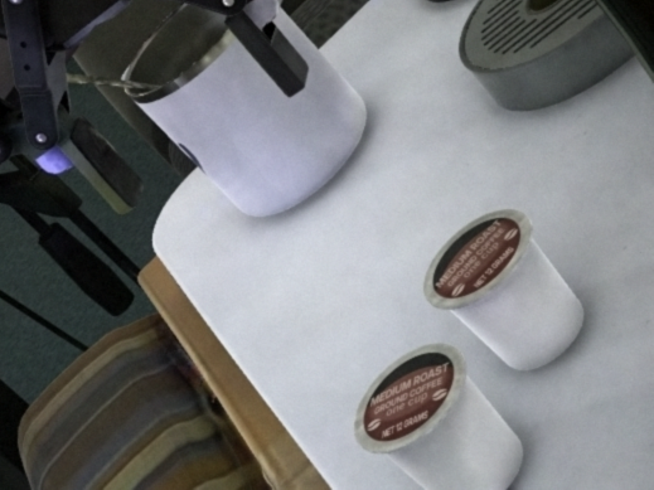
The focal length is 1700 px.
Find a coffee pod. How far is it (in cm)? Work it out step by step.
Position in the image: (416, 391)
Endpoints: (393, 462), (487, 400)
Size in pixels = sqrt((487 - 393)^2 + (462 - 400)^2) = 113 px
Real size ≈ 4.0 cm
Depth = focal length * real size / size in pixels = 1700 * 4.0 / 113 = 60.2 cm
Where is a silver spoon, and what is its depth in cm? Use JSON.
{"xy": [90, 78], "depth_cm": 86.3}
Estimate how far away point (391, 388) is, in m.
0.62
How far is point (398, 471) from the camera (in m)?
0.66
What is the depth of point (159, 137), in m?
1.84
